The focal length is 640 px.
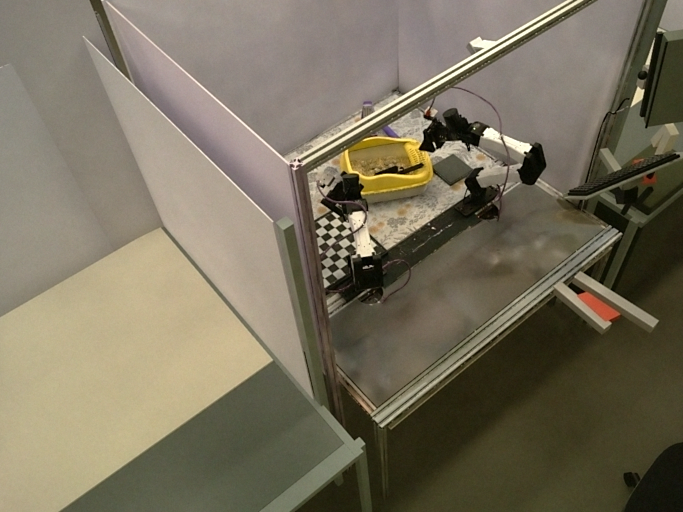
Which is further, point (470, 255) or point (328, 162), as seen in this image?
point (328, 162)

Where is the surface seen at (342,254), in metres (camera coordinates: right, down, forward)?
(0.004, -0.006, 2.469)

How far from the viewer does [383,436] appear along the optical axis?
2183 millimetres

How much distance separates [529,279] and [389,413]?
741 millimetres

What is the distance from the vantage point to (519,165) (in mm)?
2365

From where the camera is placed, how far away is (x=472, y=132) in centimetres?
233.0

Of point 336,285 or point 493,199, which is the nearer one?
point 336,285

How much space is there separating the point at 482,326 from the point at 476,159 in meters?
0.847

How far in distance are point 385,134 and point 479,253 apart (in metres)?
0.781

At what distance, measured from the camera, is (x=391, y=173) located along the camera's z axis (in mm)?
2716

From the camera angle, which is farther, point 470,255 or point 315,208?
point 315,208

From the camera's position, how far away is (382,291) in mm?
2469

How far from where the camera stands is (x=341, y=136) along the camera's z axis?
55.63 inches

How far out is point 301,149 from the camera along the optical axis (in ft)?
9.495

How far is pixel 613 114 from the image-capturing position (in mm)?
2166

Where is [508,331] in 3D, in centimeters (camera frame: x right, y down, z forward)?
(60.2, 27.3, 232.0)

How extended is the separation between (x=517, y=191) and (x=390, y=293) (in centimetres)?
73.1
